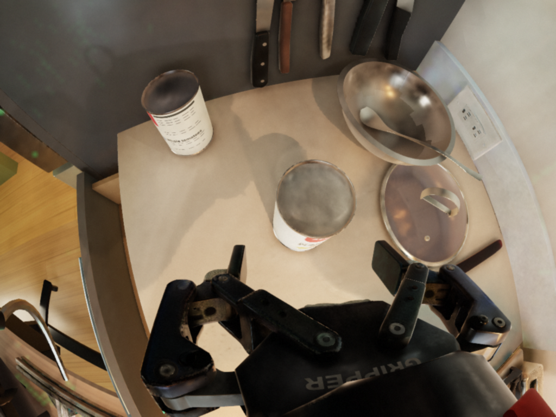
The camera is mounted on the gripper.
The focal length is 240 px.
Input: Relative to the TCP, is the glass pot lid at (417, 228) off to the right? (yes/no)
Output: yes
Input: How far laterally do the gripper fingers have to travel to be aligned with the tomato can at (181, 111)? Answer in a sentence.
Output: Measured left/right from the fingertips, the tomato can at (181, 111) sits 0.126 metres left.
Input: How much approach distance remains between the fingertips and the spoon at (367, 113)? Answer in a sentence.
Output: Ignoring sideways offset, the spoon at (367, 113) is ahead of the fingertips along the gripper's axis by 0.242 metres.
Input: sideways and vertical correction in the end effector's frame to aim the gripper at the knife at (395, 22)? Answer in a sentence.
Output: To center the knife at (395, 22) on the tool axis, the gripper moves 0.175 metres right and 0.278 metres up.
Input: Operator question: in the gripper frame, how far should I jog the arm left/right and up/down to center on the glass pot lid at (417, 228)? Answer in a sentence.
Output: The alignment correction needed for the glass pot lid at (417, 228) in the tool frame is 0.185 metres right and 0.042 metres down.
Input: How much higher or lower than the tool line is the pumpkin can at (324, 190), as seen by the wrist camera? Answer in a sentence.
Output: To bring the jaws onto the pumpkin can at (324, 190) vertically in the wrist view, the gripper should travel 0.027 metres up.
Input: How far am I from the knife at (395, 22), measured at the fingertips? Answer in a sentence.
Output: The knife at (395, 22) lies roughly 0.377 metres from the fingertips.
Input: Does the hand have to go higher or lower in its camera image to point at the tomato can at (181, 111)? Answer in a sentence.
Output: In the camera picture, the vertical way to aim at the tomato can at (181, 111) is up.
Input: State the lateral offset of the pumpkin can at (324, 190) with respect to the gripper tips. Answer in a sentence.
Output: The left/right gap between the gripper fingers and the pumpkin can at (324, 190) measures 0.025 metres right.
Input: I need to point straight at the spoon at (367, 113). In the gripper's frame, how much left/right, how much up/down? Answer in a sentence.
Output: The alignment correction needed for the spoon at (367, 113) in the end effector's frame is 0.144 metres right and 0.122 metres up.
